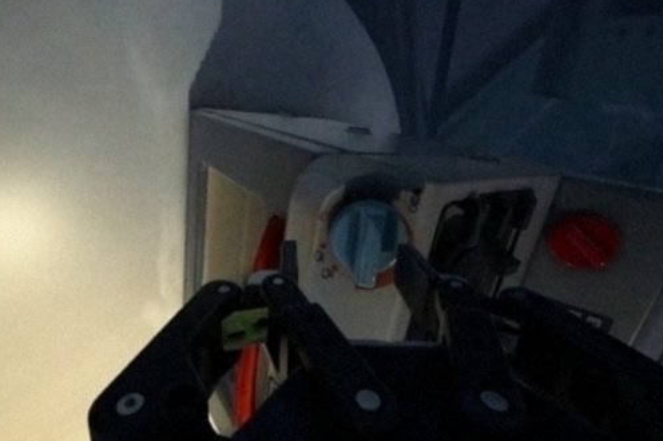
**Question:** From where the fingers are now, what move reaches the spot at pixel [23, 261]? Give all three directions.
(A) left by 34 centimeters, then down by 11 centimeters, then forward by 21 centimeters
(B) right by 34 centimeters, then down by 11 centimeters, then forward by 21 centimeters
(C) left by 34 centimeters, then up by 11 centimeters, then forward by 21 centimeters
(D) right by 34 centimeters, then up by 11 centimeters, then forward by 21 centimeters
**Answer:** (A)

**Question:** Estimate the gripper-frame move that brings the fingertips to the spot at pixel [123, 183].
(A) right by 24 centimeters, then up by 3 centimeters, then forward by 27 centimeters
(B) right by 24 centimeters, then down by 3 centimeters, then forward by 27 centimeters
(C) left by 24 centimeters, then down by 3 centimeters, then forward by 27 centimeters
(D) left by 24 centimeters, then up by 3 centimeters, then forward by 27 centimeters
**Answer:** (C)

